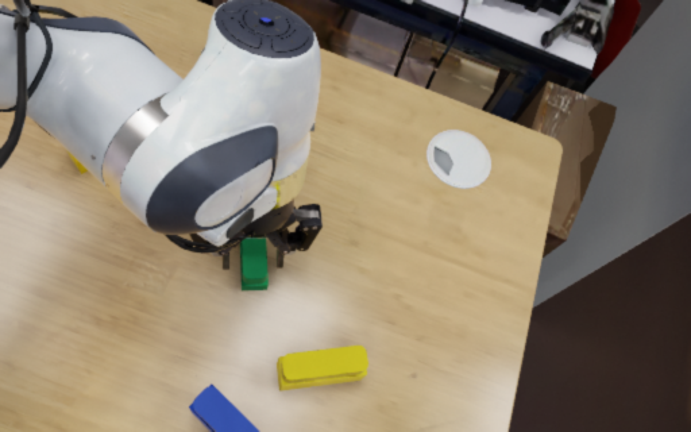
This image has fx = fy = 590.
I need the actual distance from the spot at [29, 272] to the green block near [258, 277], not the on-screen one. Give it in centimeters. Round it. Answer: The distance is about 26 cm.
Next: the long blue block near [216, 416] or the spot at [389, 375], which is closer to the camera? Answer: Pretty sure it's the long blue block near [216, 416].
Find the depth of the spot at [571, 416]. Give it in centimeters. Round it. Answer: Roughly 151 cm from the viewpoint.
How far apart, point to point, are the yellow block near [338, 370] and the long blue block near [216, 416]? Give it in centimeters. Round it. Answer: Roughly 13 cm.
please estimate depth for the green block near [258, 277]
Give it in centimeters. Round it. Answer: I'd estimate 67 cm.
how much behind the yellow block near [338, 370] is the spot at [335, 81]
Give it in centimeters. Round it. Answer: By about 23 cm.
